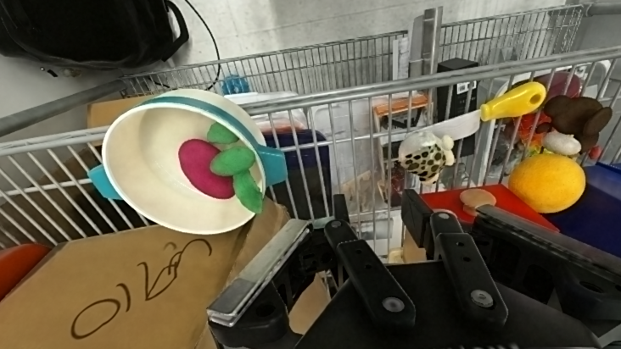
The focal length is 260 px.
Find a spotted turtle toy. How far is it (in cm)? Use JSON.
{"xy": [423, 149], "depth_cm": 25.6}
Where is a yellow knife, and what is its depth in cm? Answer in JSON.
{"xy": [527, 100], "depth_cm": 24.5}
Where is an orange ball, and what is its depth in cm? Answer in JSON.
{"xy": [537, 181], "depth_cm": 26.8}
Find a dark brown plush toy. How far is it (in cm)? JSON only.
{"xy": [582, 113], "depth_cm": 25.0}
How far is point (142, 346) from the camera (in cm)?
18.9
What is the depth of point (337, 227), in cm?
12.3
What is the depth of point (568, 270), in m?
0.087
